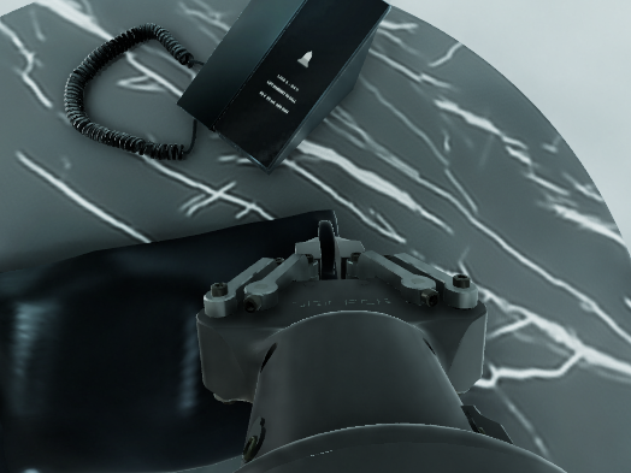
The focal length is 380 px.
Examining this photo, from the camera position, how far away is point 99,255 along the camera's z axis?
0.25m

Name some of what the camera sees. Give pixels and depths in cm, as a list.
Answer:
- black desk phone [314, 34]: 35.1 cm
- black phone cord [87, 74]: 38.1 cm
- phone handset [233, 66]: 36.0 cm

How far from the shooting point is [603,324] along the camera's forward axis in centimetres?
37.9

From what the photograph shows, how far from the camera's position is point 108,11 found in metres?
0.42

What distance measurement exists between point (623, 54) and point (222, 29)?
0.57m

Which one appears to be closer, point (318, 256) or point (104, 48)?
point (318, 256)

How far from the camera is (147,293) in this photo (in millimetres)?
239

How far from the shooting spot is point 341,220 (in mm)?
378

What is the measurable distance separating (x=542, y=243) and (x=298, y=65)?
312 mm

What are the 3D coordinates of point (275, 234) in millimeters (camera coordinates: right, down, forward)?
(-26, -2, 246)

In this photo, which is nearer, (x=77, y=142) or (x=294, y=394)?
(x=294, y=394)

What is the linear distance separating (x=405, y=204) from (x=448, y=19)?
645mm

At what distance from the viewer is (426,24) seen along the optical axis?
48.3cm

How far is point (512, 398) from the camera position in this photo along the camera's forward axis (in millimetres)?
344

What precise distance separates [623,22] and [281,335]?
27.72 inches

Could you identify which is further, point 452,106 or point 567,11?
point 567,11

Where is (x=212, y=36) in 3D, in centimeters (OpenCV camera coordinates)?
(-12.1, -23.5, 43.1)

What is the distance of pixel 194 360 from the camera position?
0.745ft
